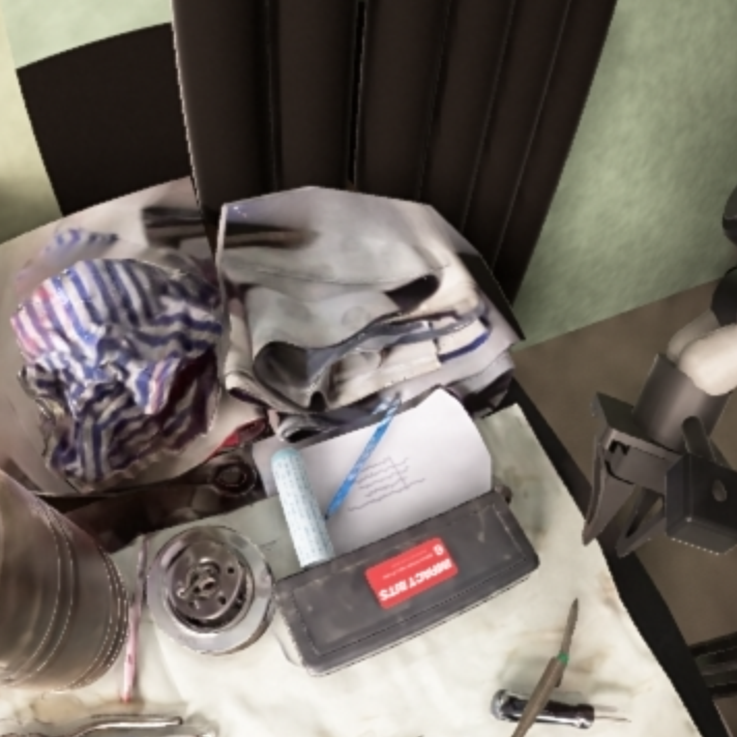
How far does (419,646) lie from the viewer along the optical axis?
13.14 inches

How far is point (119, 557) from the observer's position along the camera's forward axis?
0.361 m

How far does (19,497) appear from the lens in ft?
0.738

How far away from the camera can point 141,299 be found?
33.7 centimetres

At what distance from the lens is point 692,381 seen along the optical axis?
9.04 inches

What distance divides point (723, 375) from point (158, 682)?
460 millimetres

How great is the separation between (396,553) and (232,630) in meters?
0.140

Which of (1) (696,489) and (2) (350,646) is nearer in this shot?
(1) (696,489)

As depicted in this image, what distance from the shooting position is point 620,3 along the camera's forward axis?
2.195 ft

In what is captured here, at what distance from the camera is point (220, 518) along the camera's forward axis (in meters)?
0.394

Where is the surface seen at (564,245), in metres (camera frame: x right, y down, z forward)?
(0.561, -0.365, 1.258)

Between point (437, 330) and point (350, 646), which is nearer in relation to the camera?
point (350, 646)

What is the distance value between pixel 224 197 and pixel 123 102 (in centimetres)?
21.1

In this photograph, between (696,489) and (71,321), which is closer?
(696,489)

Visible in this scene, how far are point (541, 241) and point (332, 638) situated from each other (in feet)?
3.816

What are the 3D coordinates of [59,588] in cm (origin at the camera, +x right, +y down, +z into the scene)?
(-19.3, 13.0, 22.4)

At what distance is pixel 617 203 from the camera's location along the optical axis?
1209mm
